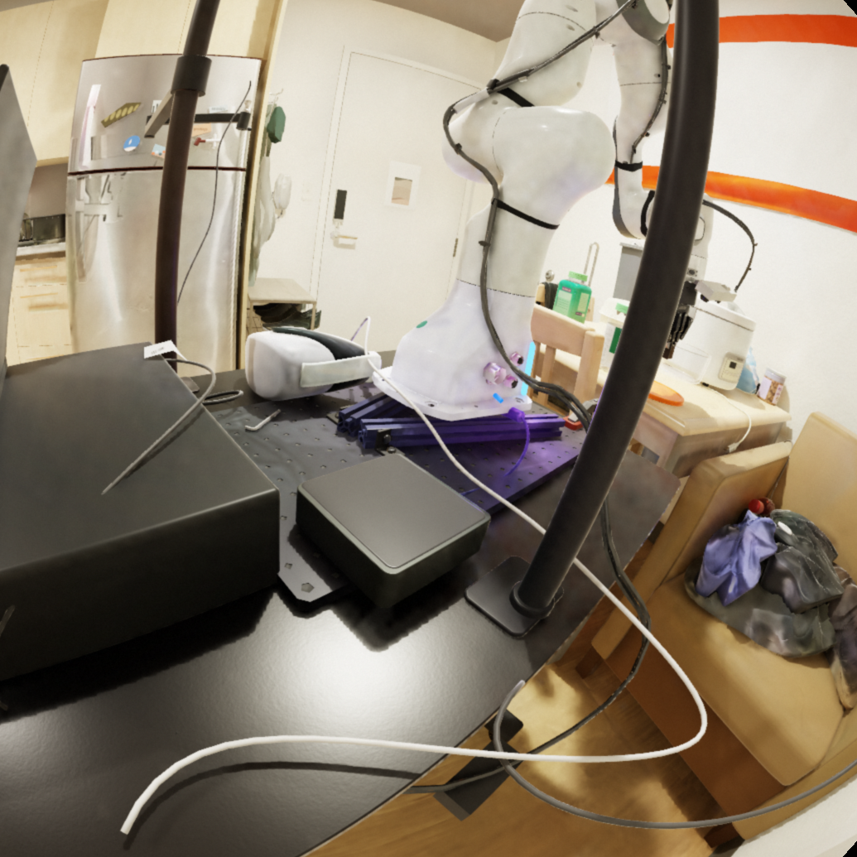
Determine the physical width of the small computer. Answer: 4.8 inches.
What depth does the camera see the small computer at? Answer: 11.9 inches.
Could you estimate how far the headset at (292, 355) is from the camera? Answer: 19.9 inches.
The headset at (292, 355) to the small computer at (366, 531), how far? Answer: 10.9 inches.
